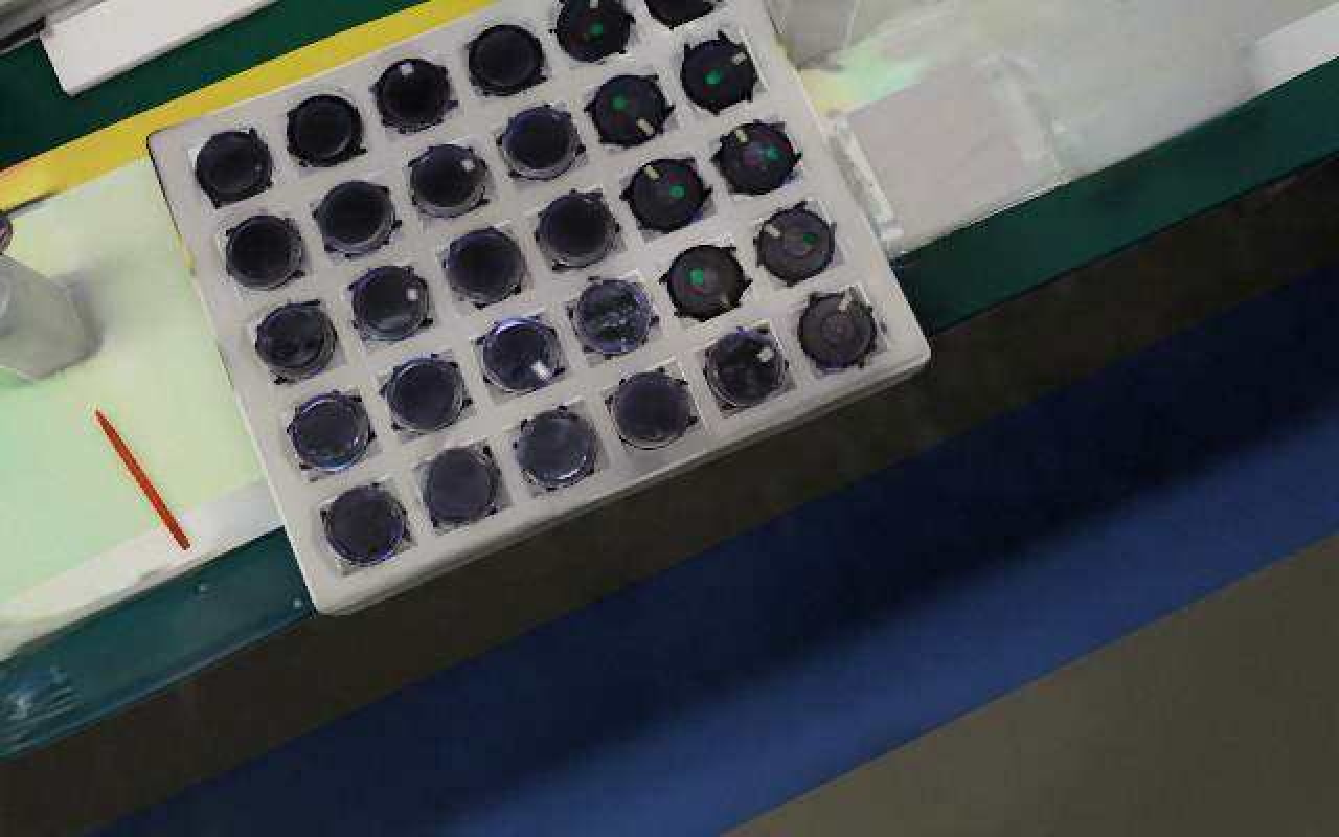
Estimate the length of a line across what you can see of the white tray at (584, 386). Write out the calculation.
True size ≈ 42.4 cm
Opposite edges: (230, 380), (834, 151)
Size in the image = sqrt((834 - 230)^2 + (380 - 151)^2) = 646 px
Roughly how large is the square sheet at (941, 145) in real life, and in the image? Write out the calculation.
True size ≈ 9.9 cm
Opposite edges: (876, 178), (999, 117)
Size in the image = sqrt((999 - 876)^2 + (178 - 117)^2) = 137 px
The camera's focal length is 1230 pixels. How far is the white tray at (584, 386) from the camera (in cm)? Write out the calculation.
Distance = focal length * true size / size in the image = 1230 * 42.4 / 646 = 80.7 cm
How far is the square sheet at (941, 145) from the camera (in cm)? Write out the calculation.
Distance = focal length * true size / size in the image = 1230 * 9.9 / 137 = 88.9 cm
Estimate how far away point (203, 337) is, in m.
0.855
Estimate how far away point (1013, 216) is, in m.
0.862
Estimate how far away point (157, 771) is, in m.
1.534
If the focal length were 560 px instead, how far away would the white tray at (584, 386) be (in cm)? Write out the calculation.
Distance = focal length * true size / size in the image = 560 * 42.4 / 646 = 36.8 cm
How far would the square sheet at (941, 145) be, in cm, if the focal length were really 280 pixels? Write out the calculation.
Distance = focal length * true size / size in the image = 280 * 9.9 / 137 = 20.2 cm
